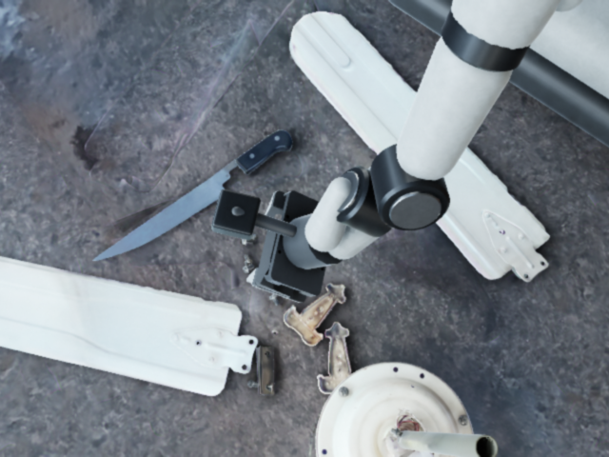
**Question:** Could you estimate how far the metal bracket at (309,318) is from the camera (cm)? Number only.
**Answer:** 89.5

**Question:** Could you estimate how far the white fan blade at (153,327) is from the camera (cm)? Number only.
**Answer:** 88.2

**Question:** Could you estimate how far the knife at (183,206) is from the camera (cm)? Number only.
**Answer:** 93.5

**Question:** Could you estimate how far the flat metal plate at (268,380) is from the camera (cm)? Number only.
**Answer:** 86.9

